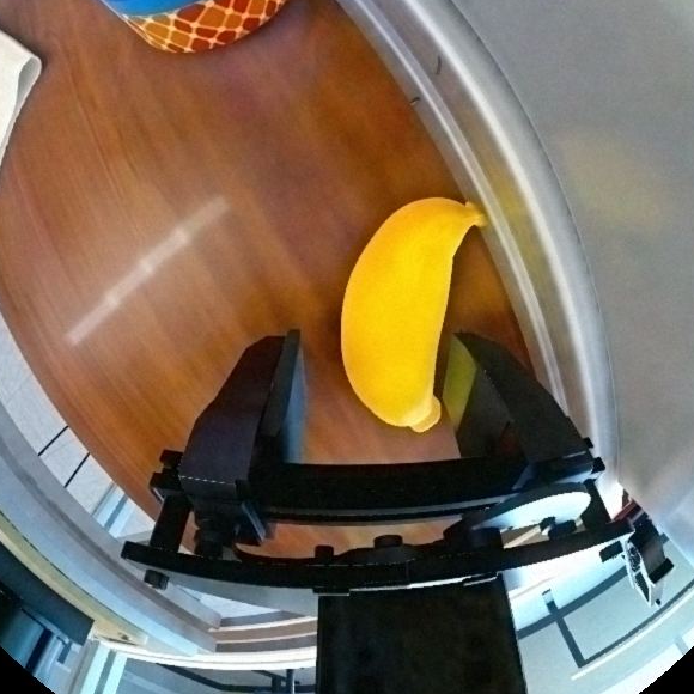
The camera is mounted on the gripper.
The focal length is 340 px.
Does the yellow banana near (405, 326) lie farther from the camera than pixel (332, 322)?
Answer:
no
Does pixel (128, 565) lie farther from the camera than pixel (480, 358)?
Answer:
yes
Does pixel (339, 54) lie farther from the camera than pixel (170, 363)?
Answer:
no
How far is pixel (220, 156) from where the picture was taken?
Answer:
I'd say 9.0 cm.
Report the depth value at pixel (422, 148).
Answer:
Depth: 9.2 cm.
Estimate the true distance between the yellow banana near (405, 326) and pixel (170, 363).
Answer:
Around 8.7 cm, point to point.
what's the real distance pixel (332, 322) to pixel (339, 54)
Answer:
That's roughly 9.2 cm.
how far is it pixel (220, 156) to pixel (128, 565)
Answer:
Around 23.4 cm, point to point.
